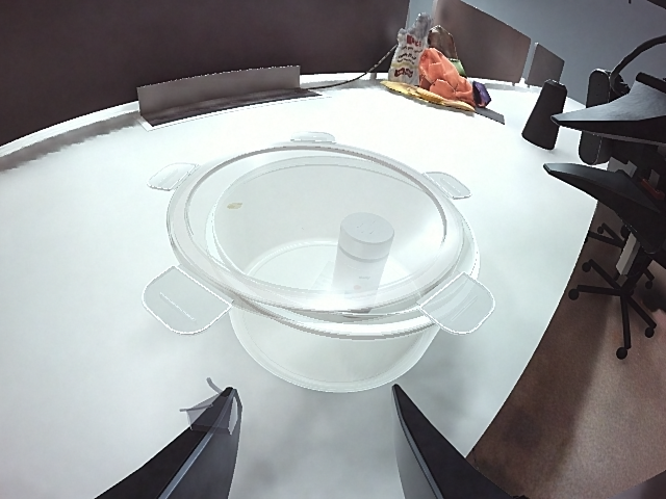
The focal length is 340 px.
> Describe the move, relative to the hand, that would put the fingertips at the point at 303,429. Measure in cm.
left 0.9, then down 6.4, then forward 4.0
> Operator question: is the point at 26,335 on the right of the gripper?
no
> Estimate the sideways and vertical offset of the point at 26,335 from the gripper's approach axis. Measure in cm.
left 21.5, then down 3.4
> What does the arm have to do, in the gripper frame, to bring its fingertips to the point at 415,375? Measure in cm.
right 5.8, then down 5.9, then forward 7.8
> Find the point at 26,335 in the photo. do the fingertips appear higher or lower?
lower
